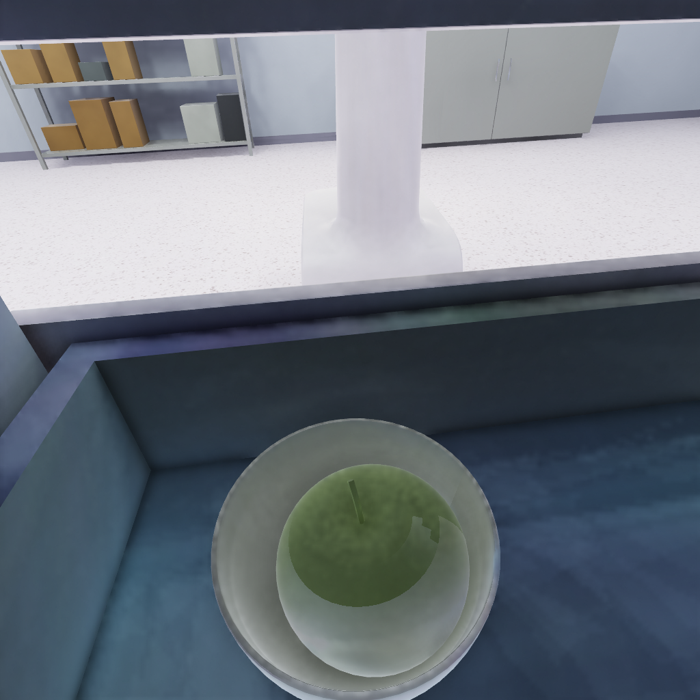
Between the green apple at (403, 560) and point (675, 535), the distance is 16.1 centimeters.
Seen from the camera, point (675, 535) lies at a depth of 19.6 centimeters.
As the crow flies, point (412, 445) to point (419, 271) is 70.1 centimeters.
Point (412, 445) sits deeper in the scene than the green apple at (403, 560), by 5.7 centimeters.
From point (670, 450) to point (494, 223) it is 170.5 centimeters.
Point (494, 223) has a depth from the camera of 176.1 centimeters.
